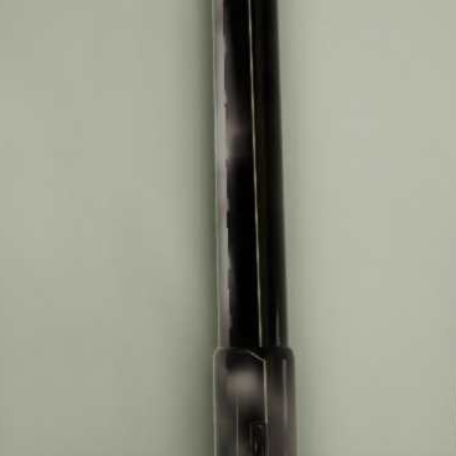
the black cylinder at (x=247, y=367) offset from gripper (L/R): Right by 0.6 centimeters
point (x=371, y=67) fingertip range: 9.6 centimeters
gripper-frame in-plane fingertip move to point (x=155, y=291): Left by 0.8 centimeters, then down by 2.7 centimeters
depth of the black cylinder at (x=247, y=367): 14.2 centimeters
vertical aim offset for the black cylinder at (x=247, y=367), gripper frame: Down by 3.2 centimeters
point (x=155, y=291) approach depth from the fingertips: 7.6 centimeters
